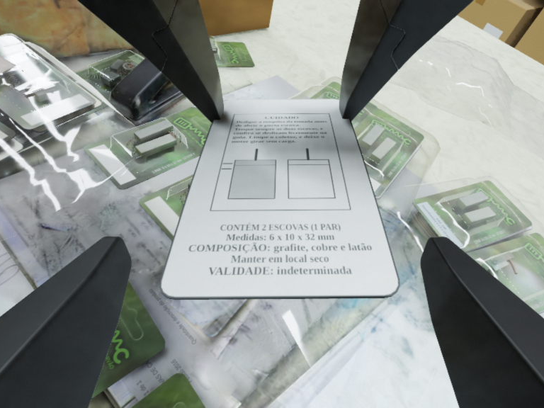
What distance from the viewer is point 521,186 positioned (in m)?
0.355

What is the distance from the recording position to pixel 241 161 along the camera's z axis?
0.116 m

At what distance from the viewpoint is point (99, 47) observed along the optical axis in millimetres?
360

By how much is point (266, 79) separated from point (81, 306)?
356 millimetres

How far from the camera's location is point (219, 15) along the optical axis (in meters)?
0.413

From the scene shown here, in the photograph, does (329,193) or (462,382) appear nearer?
(462,382)

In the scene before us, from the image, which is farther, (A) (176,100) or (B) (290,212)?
(A) (176,100)

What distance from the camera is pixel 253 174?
0.362 ft

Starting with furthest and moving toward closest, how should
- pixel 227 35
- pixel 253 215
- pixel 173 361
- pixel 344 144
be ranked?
pixel 227 35 > pixel 173 361 > pixel 344 144 > pixel 253 215

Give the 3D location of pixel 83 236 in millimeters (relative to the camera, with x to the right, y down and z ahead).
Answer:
(-122, 21, 231)

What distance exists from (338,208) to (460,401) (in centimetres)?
5.2

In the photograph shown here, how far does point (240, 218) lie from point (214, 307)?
0.452 feet

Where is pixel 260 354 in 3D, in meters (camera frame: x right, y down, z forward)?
(-0.007, 0.087, 0.204)

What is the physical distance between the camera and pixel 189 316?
0.210 meters

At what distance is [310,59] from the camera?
441 mm

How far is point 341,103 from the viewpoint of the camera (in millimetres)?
140

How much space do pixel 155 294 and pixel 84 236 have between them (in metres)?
0.063
